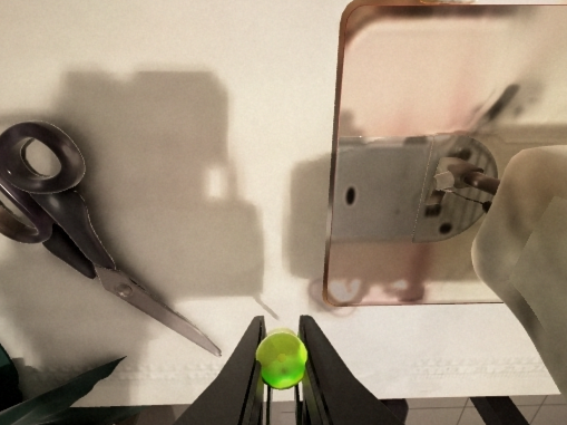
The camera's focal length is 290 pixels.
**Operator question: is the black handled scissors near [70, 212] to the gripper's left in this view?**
yes

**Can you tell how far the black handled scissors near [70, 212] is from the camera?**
The black handled scissors near [70, 212] appears at a camera distance of 168mm.

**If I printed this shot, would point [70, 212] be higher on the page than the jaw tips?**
Yes.

